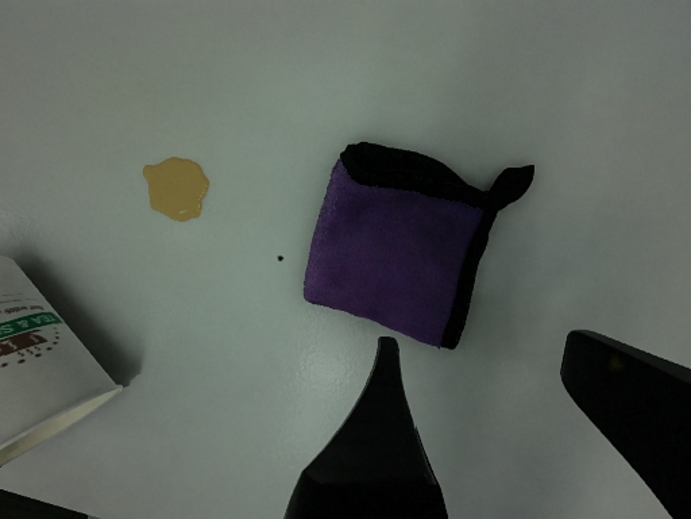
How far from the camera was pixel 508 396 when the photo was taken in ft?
0.73

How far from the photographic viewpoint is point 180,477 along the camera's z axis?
23.9cm

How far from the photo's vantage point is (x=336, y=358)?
0.23 metres

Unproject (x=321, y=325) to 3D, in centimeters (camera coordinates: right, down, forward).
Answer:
(-1.7, 4.7, 22.3)

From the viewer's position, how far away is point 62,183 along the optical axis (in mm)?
220

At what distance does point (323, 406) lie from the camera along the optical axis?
0.752 ft

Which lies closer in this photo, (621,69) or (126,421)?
(621,69)

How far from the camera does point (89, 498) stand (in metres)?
0.24

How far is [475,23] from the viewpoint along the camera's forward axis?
7.91 inches

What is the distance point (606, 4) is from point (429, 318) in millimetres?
229

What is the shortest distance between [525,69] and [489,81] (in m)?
0.02

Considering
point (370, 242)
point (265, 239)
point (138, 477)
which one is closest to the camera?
point (370, 242)

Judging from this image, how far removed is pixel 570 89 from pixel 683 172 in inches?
3.68

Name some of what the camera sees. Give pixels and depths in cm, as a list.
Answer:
- purple rag (382, 235): 19.7 cm

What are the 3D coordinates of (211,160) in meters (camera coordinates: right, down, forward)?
(-0.093, -0.069, 0.215)

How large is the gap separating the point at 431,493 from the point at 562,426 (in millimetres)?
250

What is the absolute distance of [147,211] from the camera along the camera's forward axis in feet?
0.72
